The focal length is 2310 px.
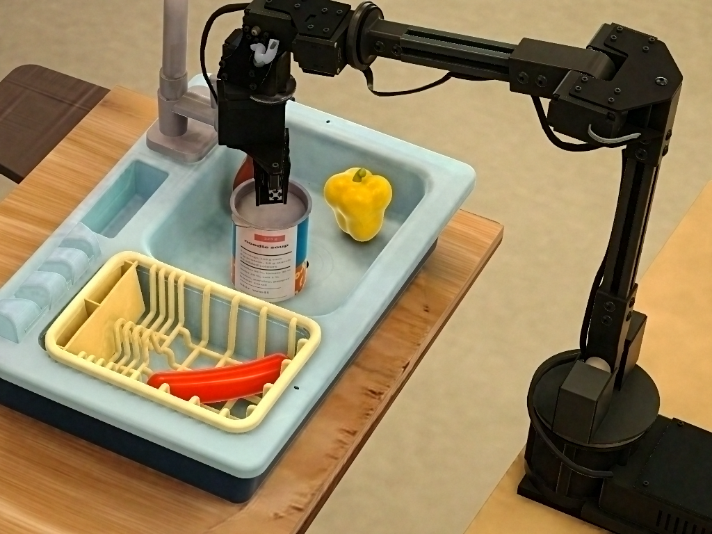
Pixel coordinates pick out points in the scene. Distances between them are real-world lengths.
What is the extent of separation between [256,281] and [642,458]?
342 millimetres

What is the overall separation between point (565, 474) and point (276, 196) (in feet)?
1.012

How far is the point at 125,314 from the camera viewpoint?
1.814 m

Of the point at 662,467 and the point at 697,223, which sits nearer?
the point at 662,467

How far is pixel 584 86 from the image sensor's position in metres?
1.567

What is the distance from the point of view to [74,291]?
70.97 inches

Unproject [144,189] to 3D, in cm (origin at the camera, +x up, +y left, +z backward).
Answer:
(6.5, 17.8, -194.1)

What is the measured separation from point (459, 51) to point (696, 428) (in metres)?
0.384

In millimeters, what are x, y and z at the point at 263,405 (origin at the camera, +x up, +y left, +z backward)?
(-102, 69, -1710)

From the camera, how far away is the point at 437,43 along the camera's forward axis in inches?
64.32

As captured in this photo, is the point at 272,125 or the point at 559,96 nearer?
the point at 559,96

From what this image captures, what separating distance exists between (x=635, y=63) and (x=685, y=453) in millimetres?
350

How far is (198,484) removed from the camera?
1757 millimetres

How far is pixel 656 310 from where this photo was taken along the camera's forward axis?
198.5 cm

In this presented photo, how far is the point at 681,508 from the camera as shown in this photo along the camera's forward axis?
1748mm

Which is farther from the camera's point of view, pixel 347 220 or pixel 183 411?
pixel 347 220

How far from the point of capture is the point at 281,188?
69.01 inches

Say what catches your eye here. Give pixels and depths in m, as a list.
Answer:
- yellow pepper [365,210]: 1.907 m
- yellow dish rack [87,322]: 1.769 m
- grey toy faucet spout [174,48]: 1.874 m
